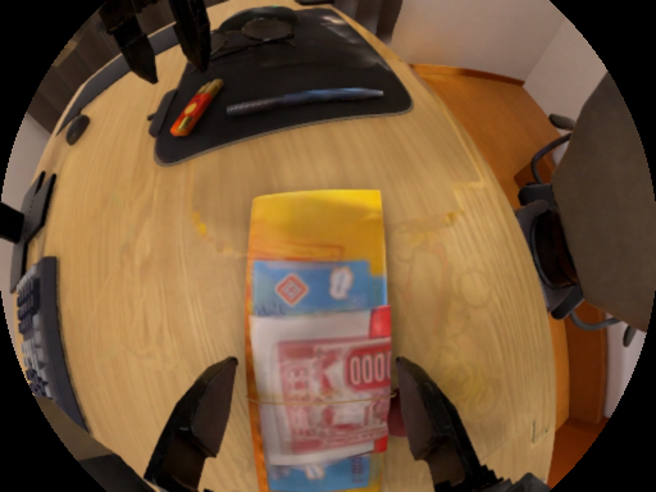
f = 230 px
The lateral move that lines the hand up with the blue pen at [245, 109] is 6.3 centimetres to the left.
Relative to the end effector, the eyeglasses falls on the left.
Comparing the spot at [154, 156] with the spot at [383, 186], the fingertips are nearer to the spot at [383, 186].
The gripper's remaining advance to be level with the eyeglasses is 16.4 centimetres.
In image space, the end effector points at the red lighter after moving up.
Pointing the fingers straight at the spot at [144, 168] calls for a shift of 17.0 centimetres to the left and 10.8 centimetres up.
Laterally, the red lighter lies away from the gripper tips by 11.6 centimetres to the left.
